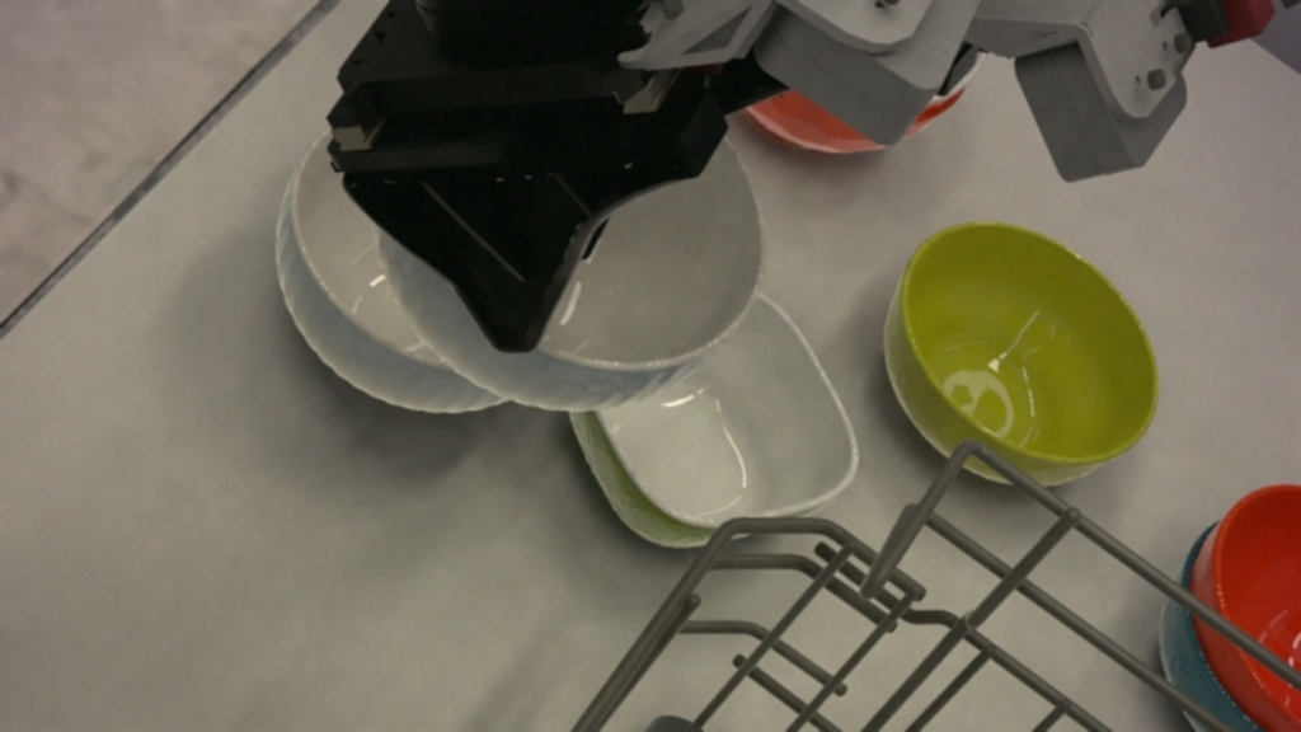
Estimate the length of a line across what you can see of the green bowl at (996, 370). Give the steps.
True size ≈ 11.6 cm
Opposite edges: (888, 312), (1158, 395)
Size in the image = √((1158 - 888)² + (395 - 312)²) = 282 px
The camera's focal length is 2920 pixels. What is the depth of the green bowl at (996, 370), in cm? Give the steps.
Depth = focal length · true size / size in the image = 2920 · 11.6 / 282 = 120.1 cm
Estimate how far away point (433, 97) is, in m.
0.695
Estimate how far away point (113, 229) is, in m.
1.057
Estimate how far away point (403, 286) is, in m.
0.827
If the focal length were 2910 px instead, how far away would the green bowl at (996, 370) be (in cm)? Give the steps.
Depth = focal length · true size / size in the image = 2910 · 11.6 / 282 = 119.7 cm
